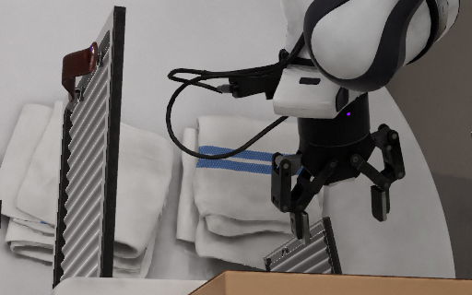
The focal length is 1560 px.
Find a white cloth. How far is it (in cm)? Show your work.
Location: (36, 243)
Endpoints: (25, 256), (34, 229)
Size in the image = √((34 - 25)² + (256 - 229)²) = 28 px
Physical size ≈ 3.3 cm
Distance = focal length × physical size / size in the image = 1560 × 3.3 / 28 = 183.9 cm
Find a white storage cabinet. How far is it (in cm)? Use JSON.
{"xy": [75, 246], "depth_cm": 110.3}
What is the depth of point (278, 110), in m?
1.534
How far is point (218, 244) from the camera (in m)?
1.784
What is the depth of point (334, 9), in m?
1.412
